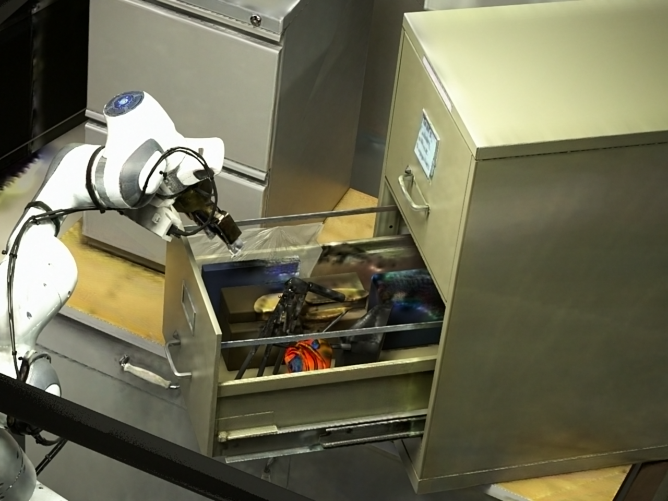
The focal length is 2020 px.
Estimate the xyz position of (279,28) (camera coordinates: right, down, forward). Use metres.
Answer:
(-0.095, -0.386, 3.516)

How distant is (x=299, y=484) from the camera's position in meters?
3.913

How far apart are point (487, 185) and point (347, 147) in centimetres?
101.6

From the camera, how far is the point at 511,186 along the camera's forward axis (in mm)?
3189

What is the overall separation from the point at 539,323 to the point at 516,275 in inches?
5.02

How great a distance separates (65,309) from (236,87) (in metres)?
0.605

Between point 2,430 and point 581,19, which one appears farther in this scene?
point 581,19

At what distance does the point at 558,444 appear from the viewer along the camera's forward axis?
11.882ft

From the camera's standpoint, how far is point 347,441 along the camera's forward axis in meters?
3.484

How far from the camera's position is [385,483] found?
380.1 cm

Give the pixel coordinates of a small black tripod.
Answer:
(289, 288)

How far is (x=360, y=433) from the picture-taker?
3482 millimetres

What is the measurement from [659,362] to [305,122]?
2.681 feet

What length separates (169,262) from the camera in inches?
139.51

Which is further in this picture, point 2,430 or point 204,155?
point 204,155

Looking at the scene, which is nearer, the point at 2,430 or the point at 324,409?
the point at 2,430

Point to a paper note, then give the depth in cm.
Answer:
(421, 147), 335.7 cm

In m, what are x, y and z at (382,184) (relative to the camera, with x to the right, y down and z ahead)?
(0.086, -0.118, 3.609)

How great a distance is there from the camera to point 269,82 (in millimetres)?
3592
